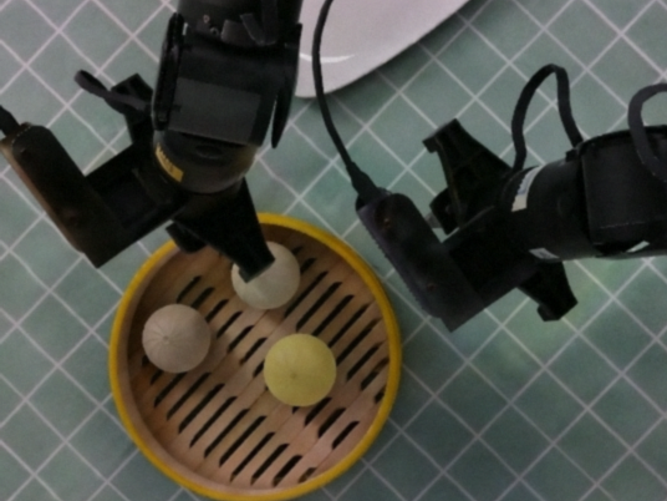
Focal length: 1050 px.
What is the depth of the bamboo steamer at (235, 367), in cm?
80.0
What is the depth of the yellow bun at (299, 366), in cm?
78.8
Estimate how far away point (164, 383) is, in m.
0.824
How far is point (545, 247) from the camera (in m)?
0.585
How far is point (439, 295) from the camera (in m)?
0.604
